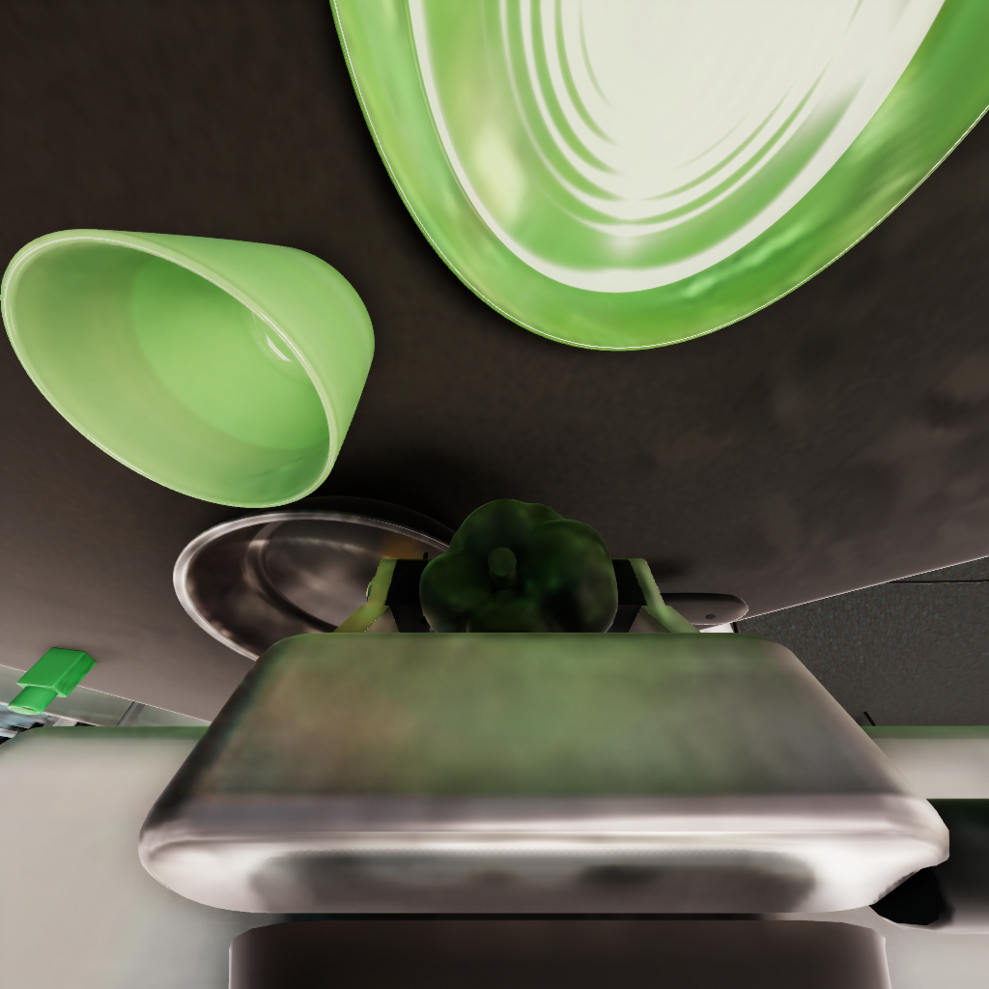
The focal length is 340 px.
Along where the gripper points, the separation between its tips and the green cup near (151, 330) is 5.2 centimeters.
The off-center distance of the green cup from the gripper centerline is 11.8 centimeters to the left.
